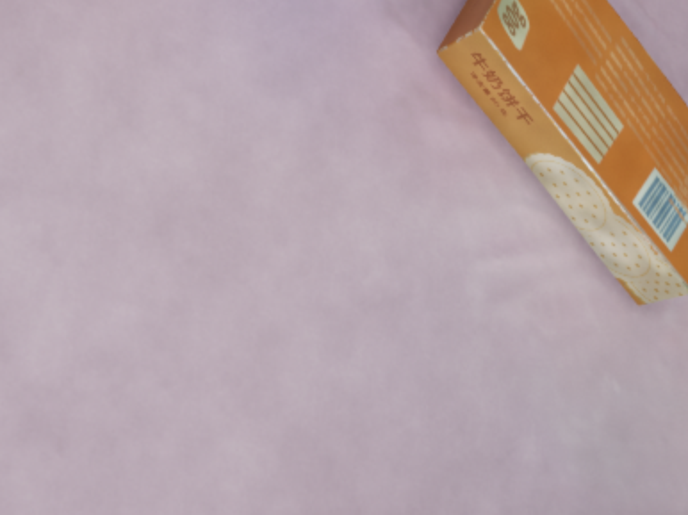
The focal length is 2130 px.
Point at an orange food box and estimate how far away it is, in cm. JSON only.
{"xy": [583, 106], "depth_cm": 124.0}
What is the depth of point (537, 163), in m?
1.263
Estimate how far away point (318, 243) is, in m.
1.191
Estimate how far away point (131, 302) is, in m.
1.127
